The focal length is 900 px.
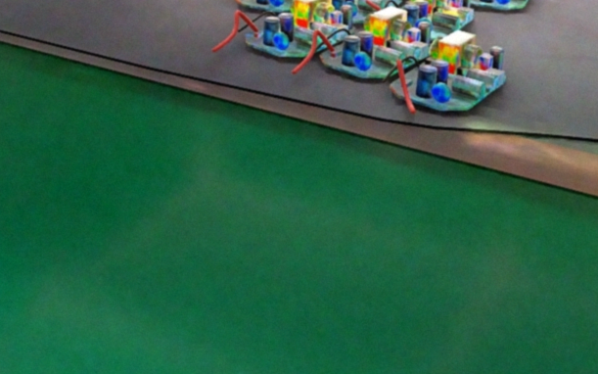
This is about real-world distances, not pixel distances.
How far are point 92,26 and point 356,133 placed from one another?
17.2 centimetres

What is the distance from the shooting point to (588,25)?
49.7 centimetres

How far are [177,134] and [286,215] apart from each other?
0.250 ft

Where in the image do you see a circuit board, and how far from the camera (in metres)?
(390,37), 0.448 metres

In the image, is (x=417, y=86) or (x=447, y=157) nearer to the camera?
(x=447, y=157)

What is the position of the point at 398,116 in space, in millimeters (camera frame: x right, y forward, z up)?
(43, 389, 31)

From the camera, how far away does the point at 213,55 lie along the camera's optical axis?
442 mm

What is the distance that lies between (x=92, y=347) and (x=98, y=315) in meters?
0.014

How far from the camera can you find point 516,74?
433 millimetres

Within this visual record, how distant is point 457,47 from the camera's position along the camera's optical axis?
41.3cm

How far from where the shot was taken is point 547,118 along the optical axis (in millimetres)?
392

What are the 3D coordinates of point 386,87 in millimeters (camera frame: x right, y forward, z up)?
(40, 415, 46)

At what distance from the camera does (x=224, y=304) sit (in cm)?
27.7

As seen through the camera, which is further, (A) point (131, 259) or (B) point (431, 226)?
(B) point (431, 226)

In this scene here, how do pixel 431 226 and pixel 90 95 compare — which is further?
pixel 90 95

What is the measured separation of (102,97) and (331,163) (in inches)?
4.53

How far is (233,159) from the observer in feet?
1.171

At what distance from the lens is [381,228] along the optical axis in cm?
31.7
